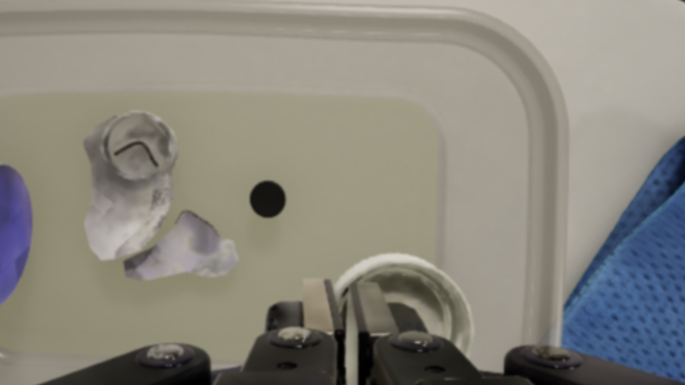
Give an estimate of the distance between the crumpled grey scrap seen at <118, 230> and the black disc seen at <268, 204>. Use cm.
~4.3 centimetres.
What's the depth of the black disc seen at <268, 204> in this frame, in cm?
~17.1 centimetres.
How far is the spot at pixel <581, 69> away from the spot at pixel <357, 322>, in cm?
~12.6 centimetres.
distance from the spot at pixel <608, 112> to the spot at pixel <301, 377>, in cm?
~15.9 centimetres.
